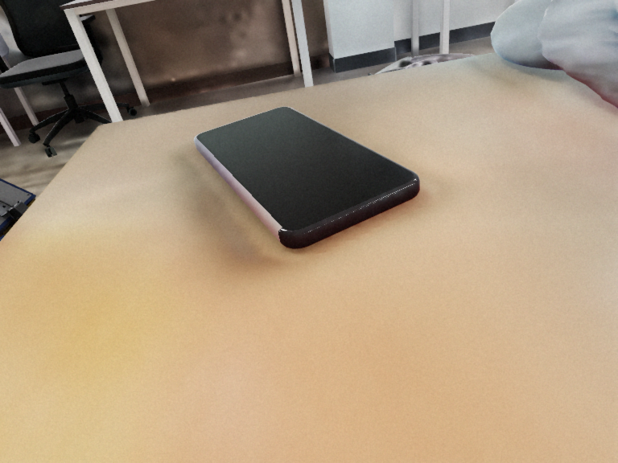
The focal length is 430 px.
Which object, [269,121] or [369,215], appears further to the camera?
[269,121]

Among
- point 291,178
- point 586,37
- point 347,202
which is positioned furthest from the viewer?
point 586,37

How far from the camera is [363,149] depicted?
23.1 centimetres

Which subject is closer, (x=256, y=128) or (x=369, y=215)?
(x=369, y=215)

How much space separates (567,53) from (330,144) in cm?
14.9

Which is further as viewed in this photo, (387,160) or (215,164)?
(215,164)

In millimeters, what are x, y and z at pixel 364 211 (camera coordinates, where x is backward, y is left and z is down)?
(-188, -24, -9)

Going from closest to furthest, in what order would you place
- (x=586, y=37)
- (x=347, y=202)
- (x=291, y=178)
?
(x=347, y=202) → (x=291, y=178) → (x=586, y=37)

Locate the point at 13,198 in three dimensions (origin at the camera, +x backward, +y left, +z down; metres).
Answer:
(-0.808, 0.556, -0.061)

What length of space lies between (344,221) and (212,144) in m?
0.12

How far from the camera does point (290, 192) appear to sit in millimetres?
206

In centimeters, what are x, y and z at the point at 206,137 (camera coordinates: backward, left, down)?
(-28.2, 6.7, -6.2)

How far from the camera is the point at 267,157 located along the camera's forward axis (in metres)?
0.24

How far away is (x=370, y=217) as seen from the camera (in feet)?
0.63

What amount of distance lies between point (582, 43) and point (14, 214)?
0.86 meters

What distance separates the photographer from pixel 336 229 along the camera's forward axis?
18.5cm

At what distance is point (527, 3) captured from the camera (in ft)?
1.07

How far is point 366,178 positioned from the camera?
0.675 feet

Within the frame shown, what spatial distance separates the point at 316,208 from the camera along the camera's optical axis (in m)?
0.19

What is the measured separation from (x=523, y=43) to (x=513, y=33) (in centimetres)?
2.1

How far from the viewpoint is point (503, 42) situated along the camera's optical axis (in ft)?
1.07

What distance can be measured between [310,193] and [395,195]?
39 millimetres
